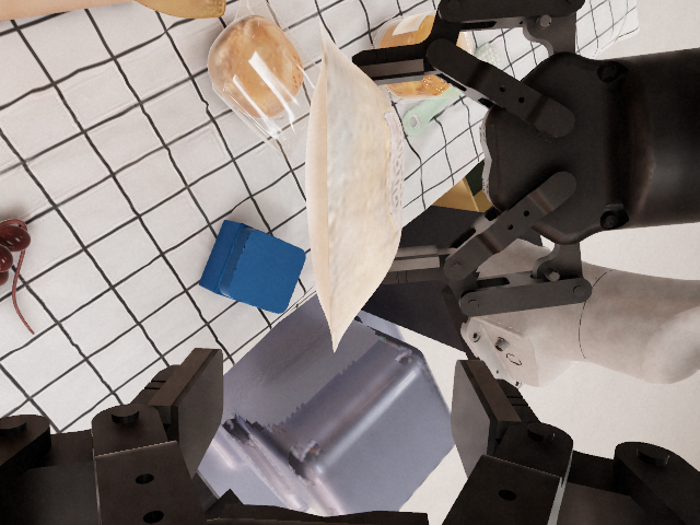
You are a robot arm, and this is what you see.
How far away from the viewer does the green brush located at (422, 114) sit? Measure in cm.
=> 60.4
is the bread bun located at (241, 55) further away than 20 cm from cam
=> yes
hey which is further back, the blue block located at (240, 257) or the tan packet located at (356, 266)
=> blue block
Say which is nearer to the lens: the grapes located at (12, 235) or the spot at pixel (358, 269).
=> spot at pixel (358, 269)
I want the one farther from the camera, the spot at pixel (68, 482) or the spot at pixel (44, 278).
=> spot at pixel (44, 278)
